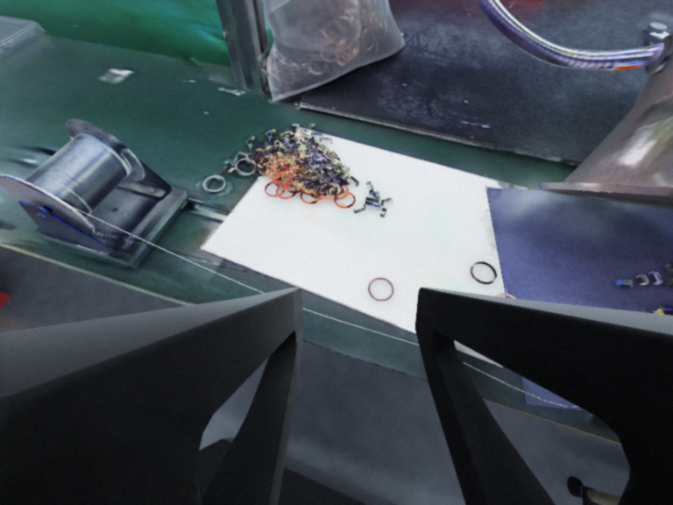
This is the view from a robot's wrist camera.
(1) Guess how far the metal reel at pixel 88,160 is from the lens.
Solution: About 25.3 cm.
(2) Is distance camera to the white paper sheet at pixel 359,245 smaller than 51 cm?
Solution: Yes.
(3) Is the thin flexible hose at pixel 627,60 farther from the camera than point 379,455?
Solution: No.
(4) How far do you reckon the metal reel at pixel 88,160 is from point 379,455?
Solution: About 101.4 cm.
